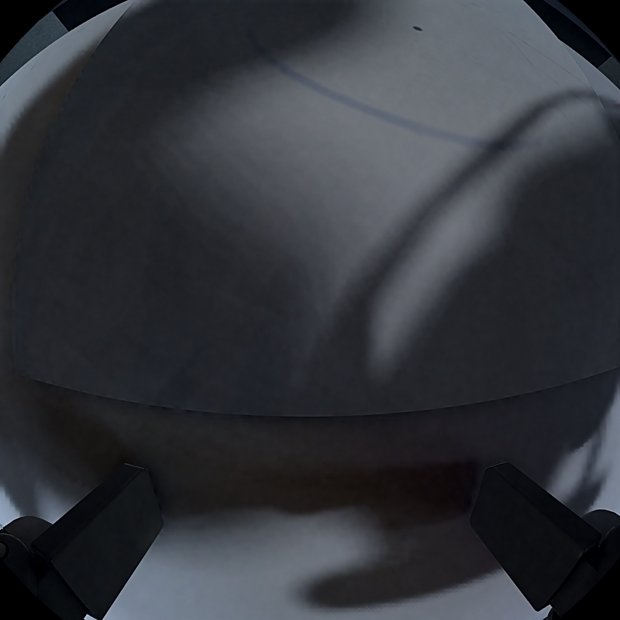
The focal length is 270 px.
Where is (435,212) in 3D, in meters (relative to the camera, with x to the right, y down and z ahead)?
(0.026, -0.020, 0.050)

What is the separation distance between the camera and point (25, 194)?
57 millimetres

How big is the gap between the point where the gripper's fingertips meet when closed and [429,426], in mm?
36

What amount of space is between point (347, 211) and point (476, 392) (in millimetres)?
46

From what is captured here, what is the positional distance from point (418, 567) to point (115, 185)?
13.9 cm

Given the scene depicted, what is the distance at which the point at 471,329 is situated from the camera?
4.9 cm

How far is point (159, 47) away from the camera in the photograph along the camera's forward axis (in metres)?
0.05

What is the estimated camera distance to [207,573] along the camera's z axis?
54 millimetres

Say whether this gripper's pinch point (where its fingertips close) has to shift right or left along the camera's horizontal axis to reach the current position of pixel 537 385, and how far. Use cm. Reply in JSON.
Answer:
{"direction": "right", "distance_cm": 5.4}

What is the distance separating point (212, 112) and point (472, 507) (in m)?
0.13

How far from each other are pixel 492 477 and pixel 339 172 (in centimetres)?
8.0

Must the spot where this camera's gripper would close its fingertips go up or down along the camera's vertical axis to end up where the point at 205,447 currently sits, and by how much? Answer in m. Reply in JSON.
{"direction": "up", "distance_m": 0.018}

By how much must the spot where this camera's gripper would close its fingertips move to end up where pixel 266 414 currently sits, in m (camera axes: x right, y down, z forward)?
(-0.010, -0.030, -0.017)

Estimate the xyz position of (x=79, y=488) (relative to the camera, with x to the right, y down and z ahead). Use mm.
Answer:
(-78, 61, 54)

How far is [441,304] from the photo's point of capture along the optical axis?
4.9 cm

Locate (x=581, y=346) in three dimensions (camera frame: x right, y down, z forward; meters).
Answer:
(0.076, 0.010, 0.049)

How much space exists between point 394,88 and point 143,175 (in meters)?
0.07

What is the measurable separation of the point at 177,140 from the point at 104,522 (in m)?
0.08

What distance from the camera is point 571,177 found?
51 millimetres

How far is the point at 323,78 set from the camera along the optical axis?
0.165 ft

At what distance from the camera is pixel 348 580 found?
0.05m

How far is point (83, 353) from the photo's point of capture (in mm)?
48
